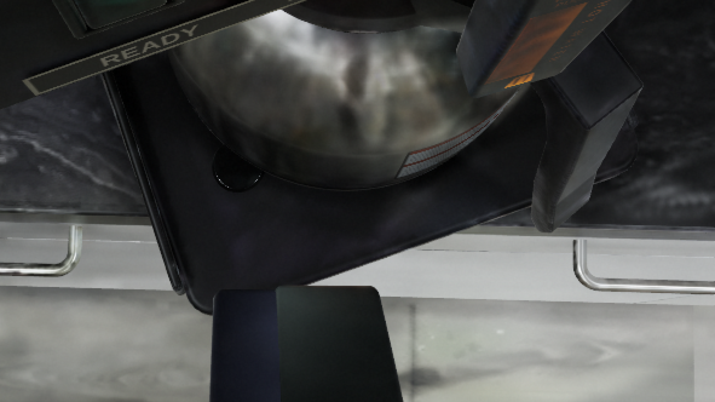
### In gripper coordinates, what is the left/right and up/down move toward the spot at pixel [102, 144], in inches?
2.9 inches left / 5.4 inches down

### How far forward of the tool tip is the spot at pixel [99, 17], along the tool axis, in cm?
6.2 centimetres

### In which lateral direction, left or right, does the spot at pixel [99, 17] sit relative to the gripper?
left

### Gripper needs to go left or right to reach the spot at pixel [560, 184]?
right

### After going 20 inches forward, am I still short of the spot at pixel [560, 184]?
no

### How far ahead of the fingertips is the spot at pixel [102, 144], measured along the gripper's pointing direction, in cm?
39.8 centimetres

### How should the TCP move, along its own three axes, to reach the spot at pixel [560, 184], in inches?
4.2 inches right / 4.1 inches down / 10.9 inches forward

